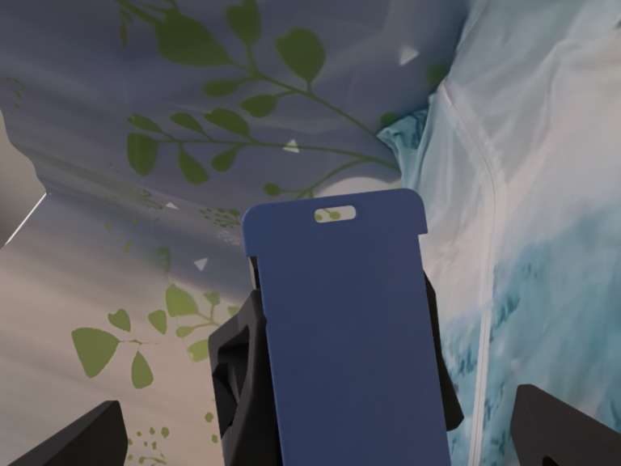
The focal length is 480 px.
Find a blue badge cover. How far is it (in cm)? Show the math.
Position in the image: (344, 408)
Endpoints: (267, 344), (431, 326)
Apparent span = √((431 − 267)² + (344 − 326)²) = 165 px
True span ≈ 5.9 cm
Distance = focal length × true span / apparent span = 480 × 5.9 / 165 = 17.2 cm
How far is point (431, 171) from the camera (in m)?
0.543
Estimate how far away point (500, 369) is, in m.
0.338
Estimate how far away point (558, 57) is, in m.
0.360
